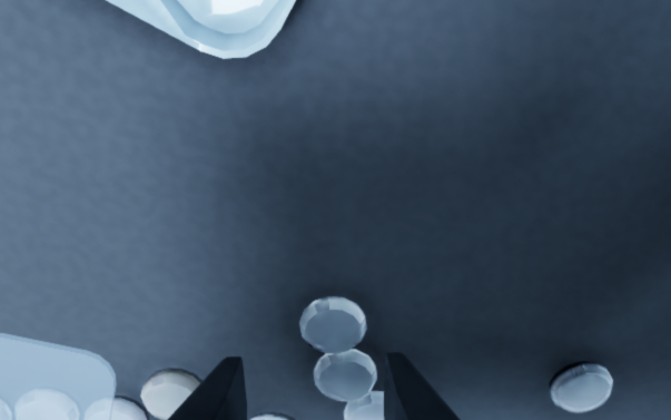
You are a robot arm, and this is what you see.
1. Which one is farther, camera-wise: the lone white button at (581, 390) or pixel (237, 15)?
the lone white button at (581, 390)
2. Tell me how far it is between pixel (191, 42) and the lone white button at (581, 390).
4.2 in
3. Between pixel (191, 42) and pixel (323, 301), which is nearer the lens?
pixel (191, 42)
4. Please give distance of pixel (169, 371) from pixel (237, 15).
3.0 in
5. Quick one: depth of pixel (169, 371)?
5.5 in
